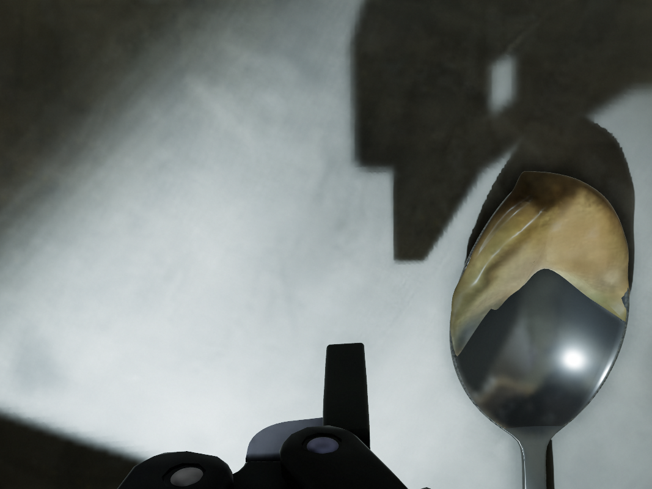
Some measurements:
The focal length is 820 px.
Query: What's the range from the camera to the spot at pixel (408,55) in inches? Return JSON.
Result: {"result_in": 7.3}
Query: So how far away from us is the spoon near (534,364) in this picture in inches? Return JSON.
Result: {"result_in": 7.9}
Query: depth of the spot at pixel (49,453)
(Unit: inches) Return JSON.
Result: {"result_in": 8.4}
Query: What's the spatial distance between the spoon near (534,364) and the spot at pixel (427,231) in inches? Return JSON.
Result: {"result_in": 1.7}
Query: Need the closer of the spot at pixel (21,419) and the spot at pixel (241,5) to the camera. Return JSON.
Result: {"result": "spot at pixel (241,5)"}
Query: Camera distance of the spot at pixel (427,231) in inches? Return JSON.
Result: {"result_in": 7.7}
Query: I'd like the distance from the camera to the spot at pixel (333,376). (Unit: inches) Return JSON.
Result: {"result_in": 5.7}
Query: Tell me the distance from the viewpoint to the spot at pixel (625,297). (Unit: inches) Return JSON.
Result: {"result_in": 7.2}
